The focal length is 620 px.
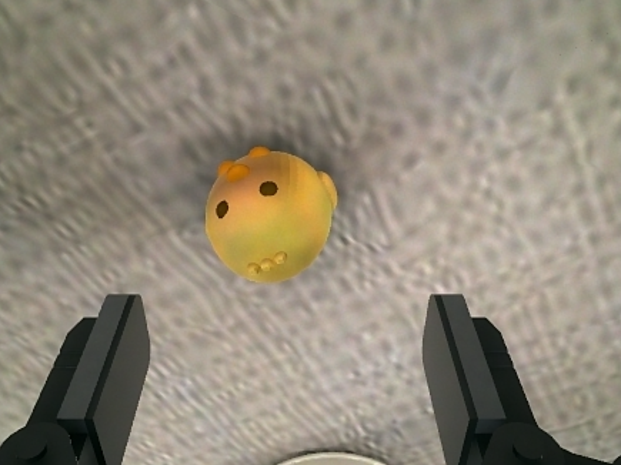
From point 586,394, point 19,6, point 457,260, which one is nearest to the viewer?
point 19,6

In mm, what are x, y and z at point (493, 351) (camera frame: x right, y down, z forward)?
(38, 25, 130)

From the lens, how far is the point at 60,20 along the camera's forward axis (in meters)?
0.15

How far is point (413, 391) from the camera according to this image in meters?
0.24

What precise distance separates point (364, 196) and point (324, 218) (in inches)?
1.21

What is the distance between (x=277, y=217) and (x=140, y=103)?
5.1 cm

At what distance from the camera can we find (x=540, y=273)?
20.6 cm

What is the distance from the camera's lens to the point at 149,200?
0.606ft

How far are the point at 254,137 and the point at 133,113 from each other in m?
0.03

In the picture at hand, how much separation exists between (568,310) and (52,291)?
177 millimetres

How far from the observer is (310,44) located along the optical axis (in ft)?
0.52

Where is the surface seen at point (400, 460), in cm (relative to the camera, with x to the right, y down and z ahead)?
(3.9, 9.8, 26.4)

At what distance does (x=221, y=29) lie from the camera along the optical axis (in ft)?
0.51

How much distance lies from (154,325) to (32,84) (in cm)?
9.1

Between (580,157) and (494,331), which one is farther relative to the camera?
(580,157)

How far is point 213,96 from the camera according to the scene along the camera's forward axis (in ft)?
0.54

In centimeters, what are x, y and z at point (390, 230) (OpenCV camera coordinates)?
(2.5, -0.1, 19.4)

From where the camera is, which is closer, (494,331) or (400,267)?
(494,331)

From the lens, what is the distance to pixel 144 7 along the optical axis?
152mm

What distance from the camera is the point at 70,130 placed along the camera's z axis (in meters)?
0.17

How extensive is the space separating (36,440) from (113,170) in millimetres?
93

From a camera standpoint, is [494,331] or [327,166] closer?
[494,331]

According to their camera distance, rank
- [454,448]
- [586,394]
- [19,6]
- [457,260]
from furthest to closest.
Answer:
[586,394], [457,260], [19,6], [454,448]
